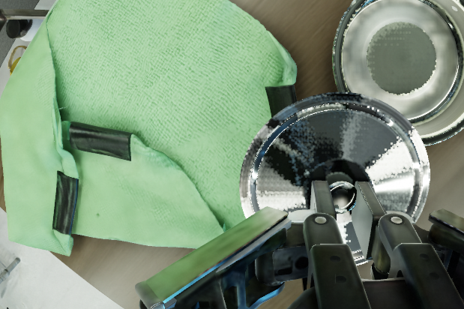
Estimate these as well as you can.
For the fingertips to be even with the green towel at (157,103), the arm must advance 2.4 inches.
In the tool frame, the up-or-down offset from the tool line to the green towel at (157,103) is 1.5 inches up.
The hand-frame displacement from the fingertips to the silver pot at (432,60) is 2.7 inches to the right, 2.7 inches up and 2.5 inches forward.
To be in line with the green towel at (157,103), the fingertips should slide 4.3 inches to the left.
